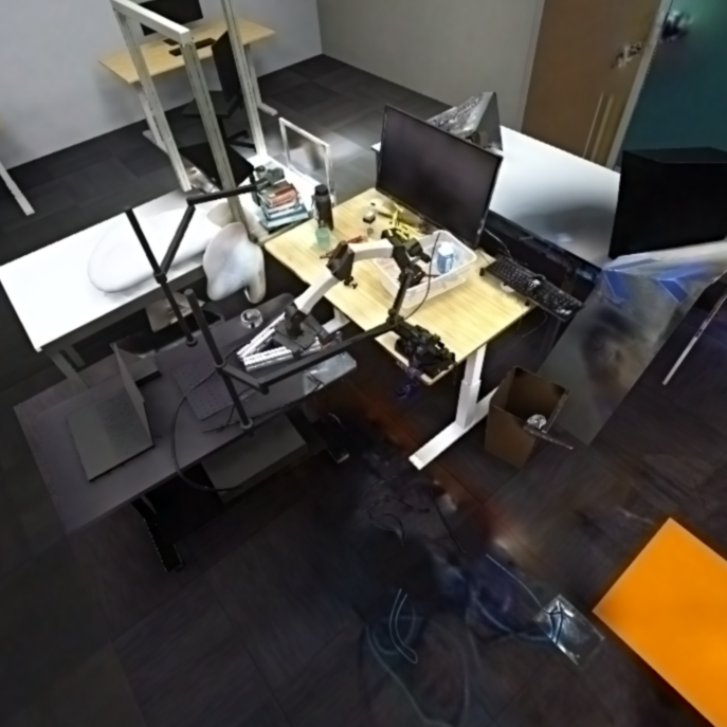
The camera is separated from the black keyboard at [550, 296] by 2.1 meters.
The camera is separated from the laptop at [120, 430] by 1.9 meters.
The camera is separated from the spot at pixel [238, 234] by 2.5 meters.
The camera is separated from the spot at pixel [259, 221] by 2.7 meters.
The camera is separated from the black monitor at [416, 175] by 2.4 meters.
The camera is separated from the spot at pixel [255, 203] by 2.8 meters.
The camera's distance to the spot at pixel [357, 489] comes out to 2.5 meters.
